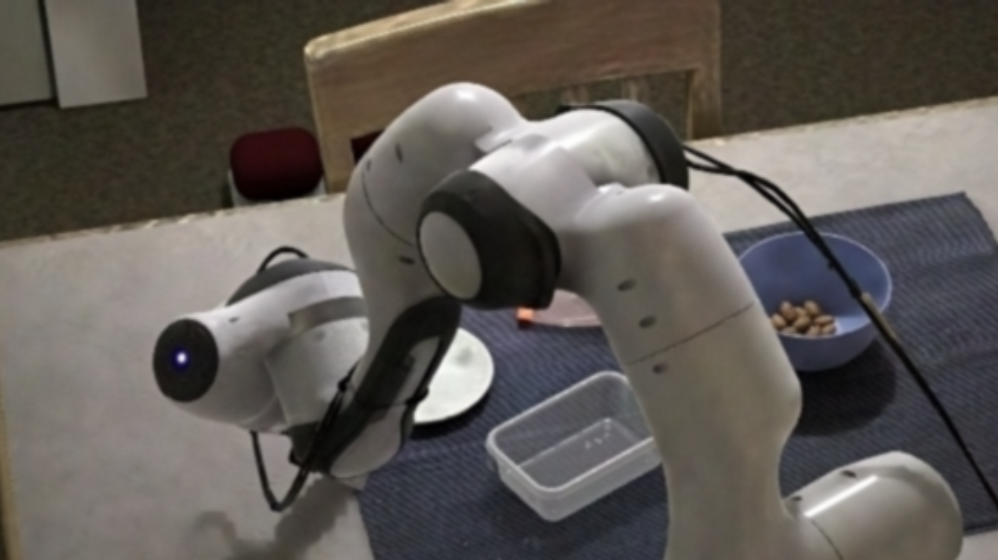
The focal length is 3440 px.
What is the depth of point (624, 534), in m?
3.034
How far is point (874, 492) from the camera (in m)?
2.450
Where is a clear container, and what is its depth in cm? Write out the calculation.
Position in the image: (568, 457)
Opposite edges: (548, 399), (600, 496)
Span in the image = √((600 − 548)² + (496 − 399)²) = 110 px
Real span ≈ 10.3 cm
Depth = focal length × real span / span in the image = 3440 × 10.3 / 110 = 322.1 cm
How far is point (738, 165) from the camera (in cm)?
342.3
